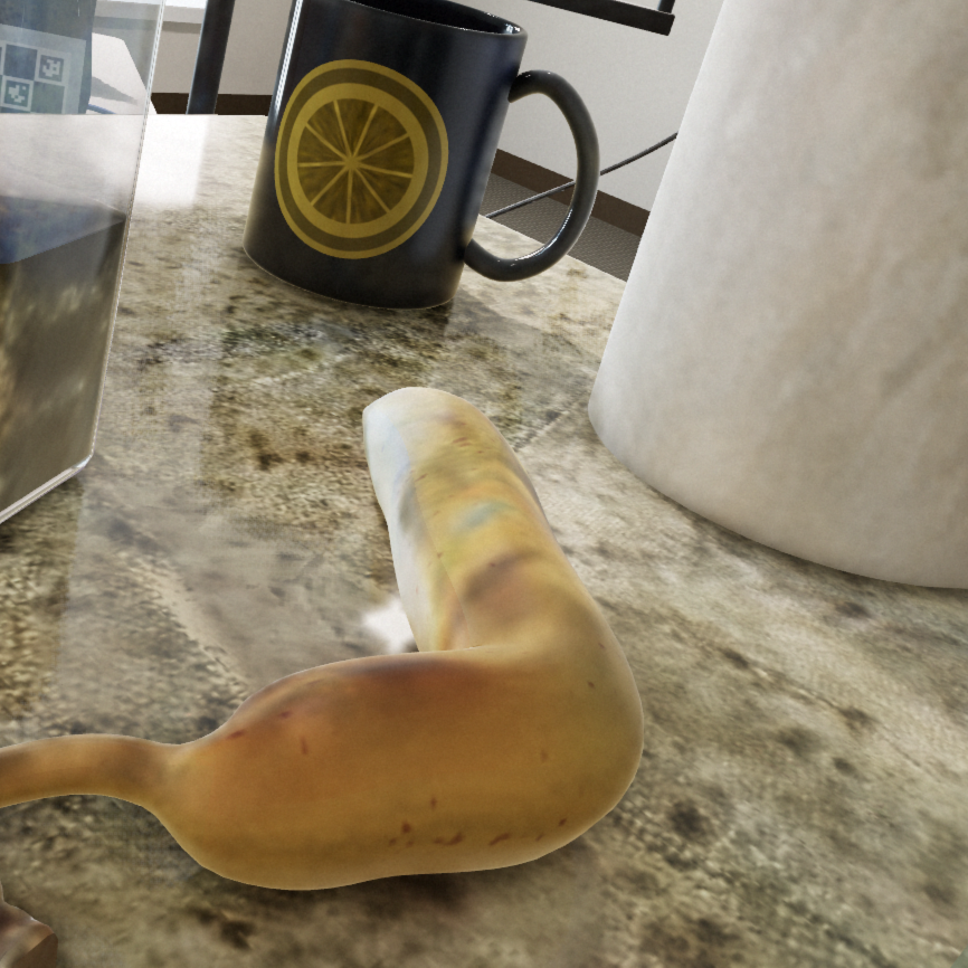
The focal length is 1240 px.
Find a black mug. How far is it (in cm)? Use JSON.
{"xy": [349, 152], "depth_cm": 41.7}
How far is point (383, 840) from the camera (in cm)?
18.1
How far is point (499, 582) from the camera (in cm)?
22.8
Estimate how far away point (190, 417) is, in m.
0.335
